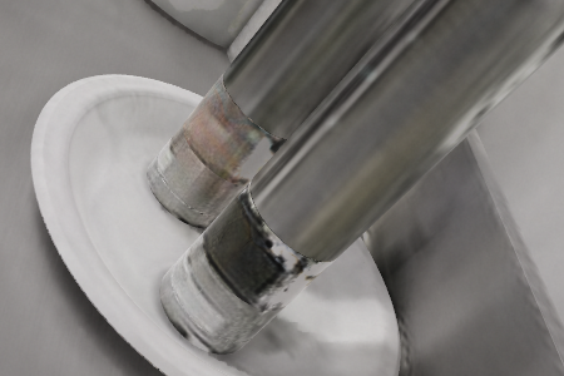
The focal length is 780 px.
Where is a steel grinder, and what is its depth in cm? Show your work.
Position in the image: (260, 278)
Endpoints: (198, 237), (275, 316)
Size in the image = √((275 − 198)² + (316 − 237)²) = 110 px
Physical size ≈ 5.0 cm
Distance = focal length × physical size / size in the image = 780 × 5.0 / 110 = 35.5 cm
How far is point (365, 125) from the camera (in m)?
0.289
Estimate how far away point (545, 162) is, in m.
0.450
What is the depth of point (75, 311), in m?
0.323
